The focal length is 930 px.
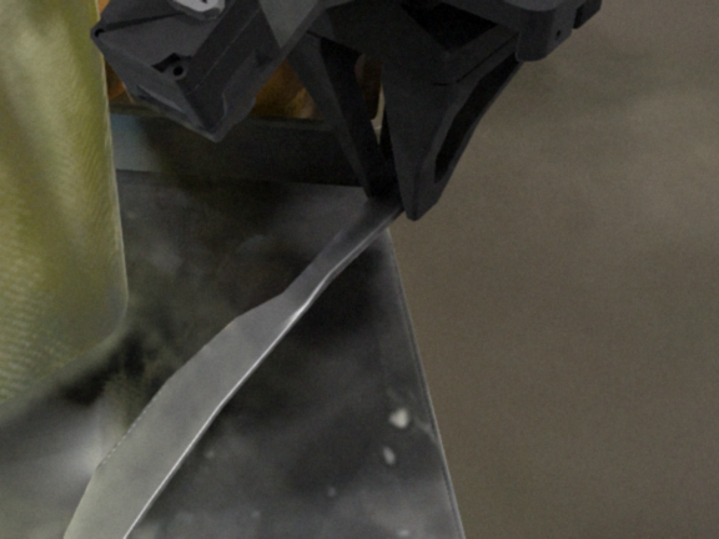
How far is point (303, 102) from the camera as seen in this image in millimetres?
417

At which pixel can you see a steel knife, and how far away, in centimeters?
(192, 388), 25.8 centimeters

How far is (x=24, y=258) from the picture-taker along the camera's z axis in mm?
281

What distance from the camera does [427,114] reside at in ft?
0.797

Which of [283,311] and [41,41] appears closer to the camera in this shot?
[41,41]

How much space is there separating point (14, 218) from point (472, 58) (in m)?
0.137

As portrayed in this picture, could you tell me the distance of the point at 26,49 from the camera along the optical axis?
0.238 meters

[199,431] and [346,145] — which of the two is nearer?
[199,431]

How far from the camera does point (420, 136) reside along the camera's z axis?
25.5 centimetres

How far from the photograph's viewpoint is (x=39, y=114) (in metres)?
0.253

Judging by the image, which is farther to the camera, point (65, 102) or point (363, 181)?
point (363, 181)

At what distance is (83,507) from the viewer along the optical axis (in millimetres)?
233

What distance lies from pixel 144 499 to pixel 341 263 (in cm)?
9.4

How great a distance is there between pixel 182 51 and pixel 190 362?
0.370 ft

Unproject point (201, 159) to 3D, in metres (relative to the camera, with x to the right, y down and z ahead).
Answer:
(-0.067, -0.047, 0.399)

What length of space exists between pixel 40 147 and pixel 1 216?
0.90 inches

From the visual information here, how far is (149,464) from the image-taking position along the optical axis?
0.241 metres

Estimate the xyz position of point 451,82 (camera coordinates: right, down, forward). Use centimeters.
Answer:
(2.3, -4.7, 23.3)
